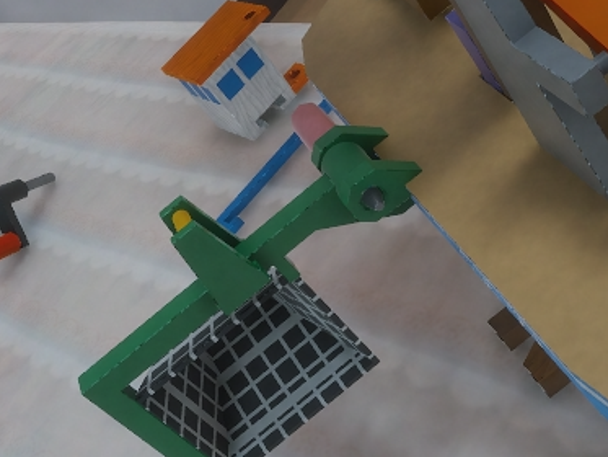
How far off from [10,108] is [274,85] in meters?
0.425

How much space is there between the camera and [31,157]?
0.899 metres

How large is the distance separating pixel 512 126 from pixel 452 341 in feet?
0.549

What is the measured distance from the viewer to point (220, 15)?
70.0 centimetres

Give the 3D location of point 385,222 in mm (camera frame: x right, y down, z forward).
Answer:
(46, -3, 551)

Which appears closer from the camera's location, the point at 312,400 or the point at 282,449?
the point at 312,400

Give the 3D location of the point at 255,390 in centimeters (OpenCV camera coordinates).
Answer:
(-2.0, 6.6, 40.6)

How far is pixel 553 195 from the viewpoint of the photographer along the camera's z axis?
290mm

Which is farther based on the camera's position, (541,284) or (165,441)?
(165,441)

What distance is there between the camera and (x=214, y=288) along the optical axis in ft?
1.111

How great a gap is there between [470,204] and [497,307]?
0.165 meters

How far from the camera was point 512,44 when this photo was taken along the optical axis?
25.0cm

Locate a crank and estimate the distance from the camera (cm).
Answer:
(4,199), 77.2 cm

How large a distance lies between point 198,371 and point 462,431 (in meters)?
0.118

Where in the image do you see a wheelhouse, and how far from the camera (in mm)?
[230, 93], 672 mm

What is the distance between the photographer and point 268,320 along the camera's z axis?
0.417 m

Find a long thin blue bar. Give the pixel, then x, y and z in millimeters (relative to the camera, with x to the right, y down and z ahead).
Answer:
(250, 193), at (-35, -23, 642)

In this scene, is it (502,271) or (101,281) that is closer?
(502,271)

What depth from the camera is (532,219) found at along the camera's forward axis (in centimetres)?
28.9

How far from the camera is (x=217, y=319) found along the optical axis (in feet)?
1.216
